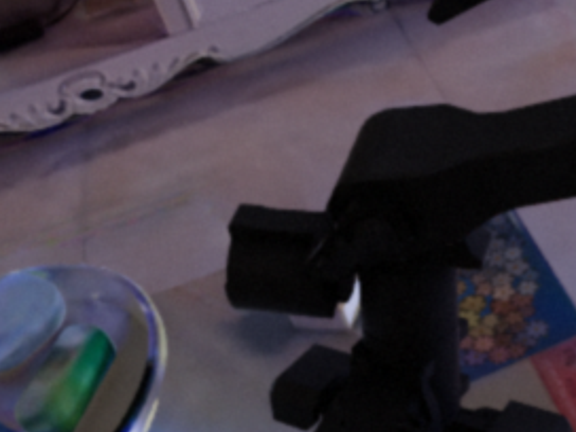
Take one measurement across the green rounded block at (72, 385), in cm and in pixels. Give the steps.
Real span ≈ 4.8 cm
Endpoints: (38, 366), (93, 397)
Span in the image = sqrt((93 - 38)^2 + (397 - 366)^2) = 63 px
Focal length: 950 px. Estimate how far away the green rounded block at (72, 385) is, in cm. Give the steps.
Distance = focal length * real span / span in the image = 950 * 4.8 / 63 = 72.4 cm
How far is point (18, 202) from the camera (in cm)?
210.0
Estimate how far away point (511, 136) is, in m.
0.452
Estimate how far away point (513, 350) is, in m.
0.759
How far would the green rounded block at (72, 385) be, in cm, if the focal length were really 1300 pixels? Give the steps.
Distance = focal length * real span / span in the image = 1300 * 4.8 / 63 = 99.0 cm
